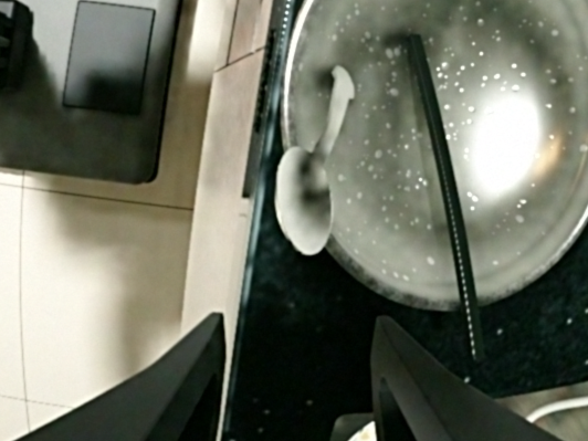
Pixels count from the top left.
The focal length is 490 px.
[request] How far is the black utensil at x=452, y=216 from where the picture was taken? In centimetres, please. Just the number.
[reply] 21.3
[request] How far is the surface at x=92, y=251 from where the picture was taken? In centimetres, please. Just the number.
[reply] 108.4
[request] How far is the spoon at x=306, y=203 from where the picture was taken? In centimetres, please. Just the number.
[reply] 17.3
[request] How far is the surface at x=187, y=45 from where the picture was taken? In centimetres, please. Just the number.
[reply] 101.6
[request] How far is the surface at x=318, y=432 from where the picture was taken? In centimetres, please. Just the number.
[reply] 30.3
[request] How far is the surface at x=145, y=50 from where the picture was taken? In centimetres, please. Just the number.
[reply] 80.7
